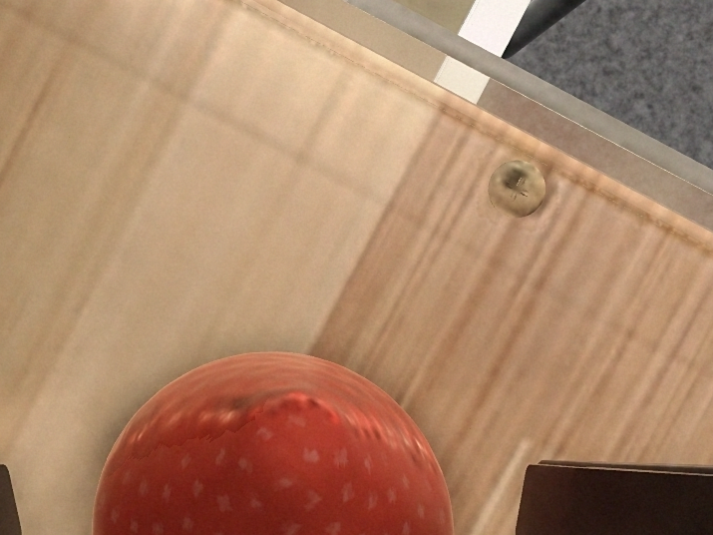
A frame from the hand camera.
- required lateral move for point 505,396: right
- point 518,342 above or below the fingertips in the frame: above
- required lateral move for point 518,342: right
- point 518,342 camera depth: 131 millimetres
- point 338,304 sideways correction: right: 9 millimetres
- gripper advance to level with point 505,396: 25 millimetres
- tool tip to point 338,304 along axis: 30 millimetres
